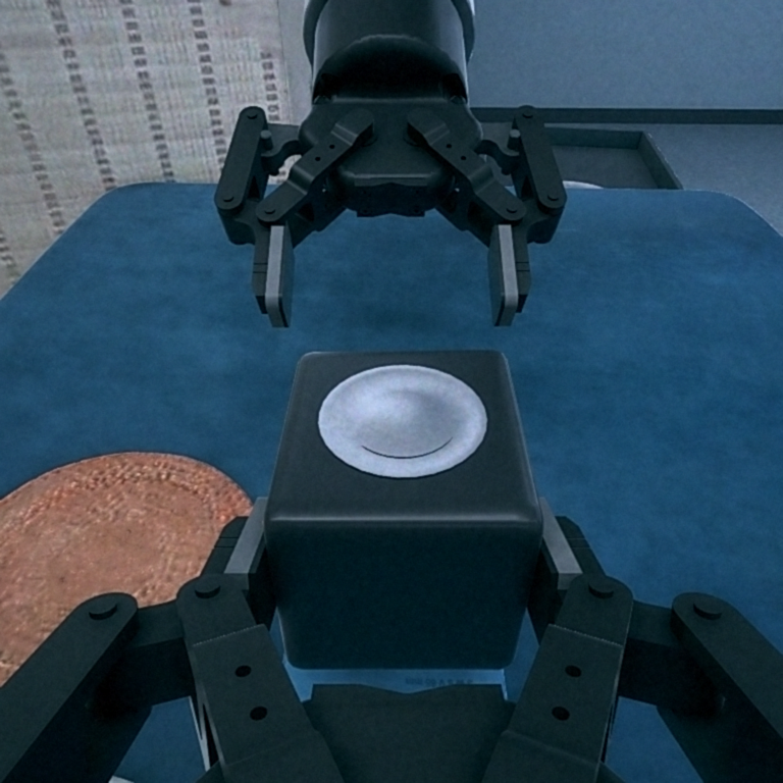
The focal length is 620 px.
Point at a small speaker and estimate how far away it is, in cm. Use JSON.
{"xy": [386, 565], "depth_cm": 13.6}
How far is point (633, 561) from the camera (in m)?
0.314
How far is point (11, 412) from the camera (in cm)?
39.9
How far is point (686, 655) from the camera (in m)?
0.113
